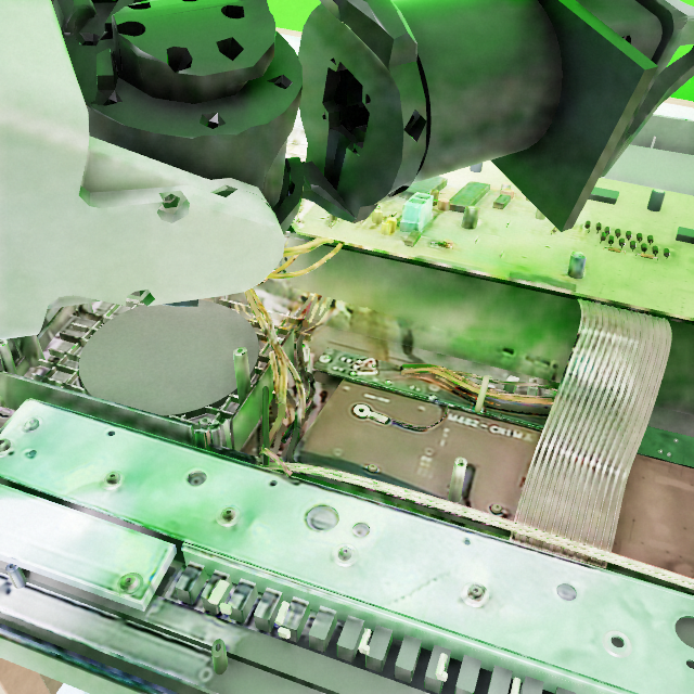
**Question:** Can you tell how far the spot at (360,569) is from the camera, in cm? Format: JSON
**Answer:** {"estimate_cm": 29.9}

**Question:** Find the depth of the spot at (601,568). In cm, please. Format: JSON
**Answer:** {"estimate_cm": 30.1}

**Question:** Can you tell me which is farther away, the spot at (51,582) or the spot at (322,354)? Format: JSON
**Answer:** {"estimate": "spot at (322,354)"}

**Question:** Say the depth of the spot at (394,488). In cm, please. Format: JSON
**Answer:** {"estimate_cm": 32.5}

**Question:** Is the spot at (266,614) in front of the spot at (195,120), as seen from the camera? Format: JSON
**Answer:** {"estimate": false}

**Question:** In three-dimensional space, how far apart are the spot at (322,354) and the spot at (601,568), in cm? Format: JSON
**Answer:** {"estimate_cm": 17.6}

